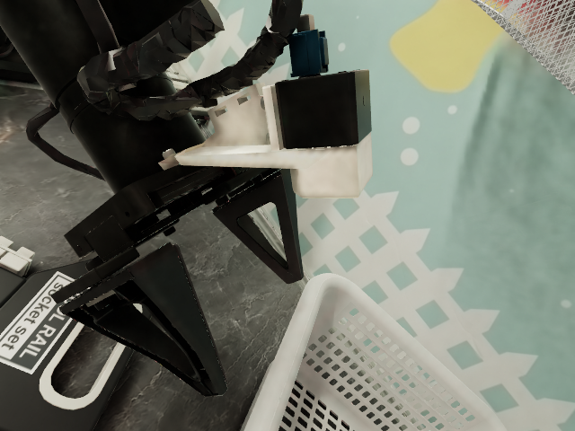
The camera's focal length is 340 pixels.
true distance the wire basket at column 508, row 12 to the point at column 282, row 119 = 32.6 centimetres
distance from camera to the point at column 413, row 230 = 43.2 centimetres
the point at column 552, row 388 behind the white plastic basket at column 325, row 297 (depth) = 7.7 centimetres
